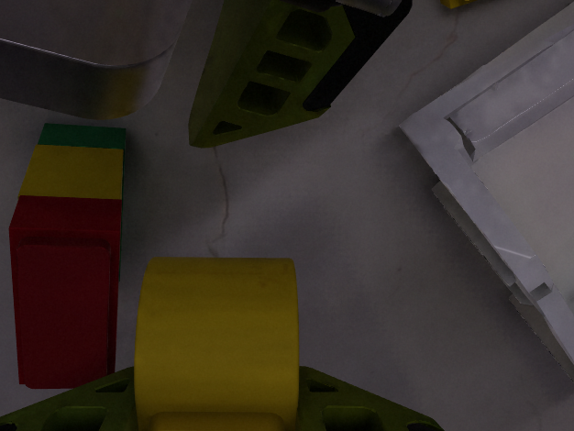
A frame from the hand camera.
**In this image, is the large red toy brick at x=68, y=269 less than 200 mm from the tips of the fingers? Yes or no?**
Yes

